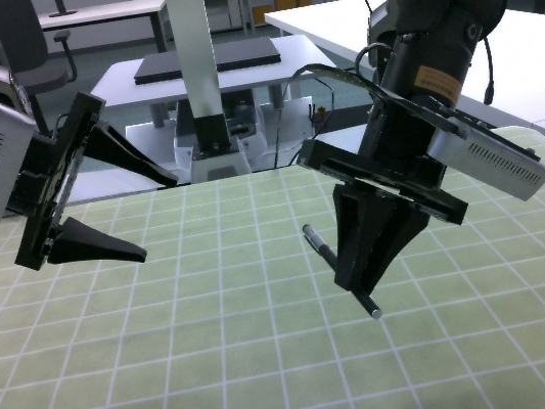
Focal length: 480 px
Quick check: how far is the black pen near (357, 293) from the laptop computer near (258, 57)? 809 millimeters.
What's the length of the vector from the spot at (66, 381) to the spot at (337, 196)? 281 millimeters.
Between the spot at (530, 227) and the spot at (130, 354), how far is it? 429 millimeters.
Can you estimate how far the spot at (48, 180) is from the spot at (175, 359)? 186 millimeters.
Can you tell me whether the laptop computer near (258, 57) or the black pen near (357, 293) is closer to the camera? The black pen.
